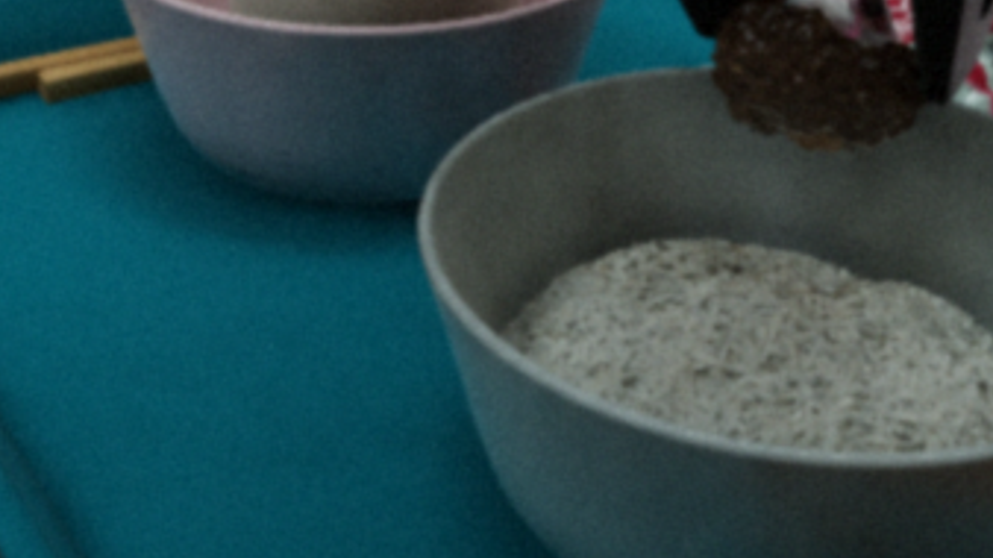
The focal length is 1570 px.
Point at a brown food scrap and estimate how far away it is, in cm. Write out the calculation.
Position in the image: (806, 77)
Opposite edges: (722, 15), (899, 135)
Apparent span = √((899 − 722)² + (135 − 15)²) = 214 px
Physical span ≈ 3.5 cm
Distance from the camera = focal length × physical span ÷ apparent span = 1570 × 3.5 ÷ 214 = 25.7 cm
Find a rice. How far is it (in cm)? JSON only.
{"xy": [765, 342], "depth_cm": 25.2}
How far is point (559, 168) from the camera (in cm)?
28.9
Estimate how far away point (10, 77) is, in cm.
38.7
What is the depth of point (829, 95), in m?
0.251
